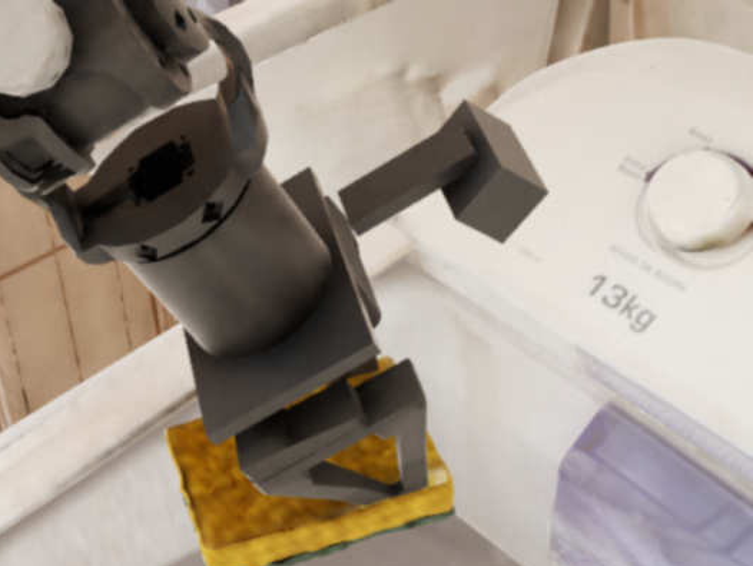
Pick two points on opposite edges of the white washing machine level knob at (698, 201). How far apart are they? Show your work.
Physical size ≈ 4.6 cm
Edges: (698, 150), (698, 251)
Apparent size = 251 - 150 = 101 px
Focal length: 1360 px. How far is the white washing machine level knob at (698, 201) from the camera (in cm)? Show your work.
Distance from the camera = focal length · physical size / apparent size = 1360 · 4.6 / 101 = 61.9 cm
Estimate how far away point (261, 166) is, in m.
0.430
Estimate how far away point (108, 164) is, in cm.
46.3
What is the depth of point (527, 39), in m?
0.911
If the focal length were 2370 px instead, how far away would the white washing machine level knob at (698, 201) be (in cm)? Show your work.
Distance from the camera = focal length · physical size / apparent size = 2370 · 4.6 / 101 = 107.9 cm
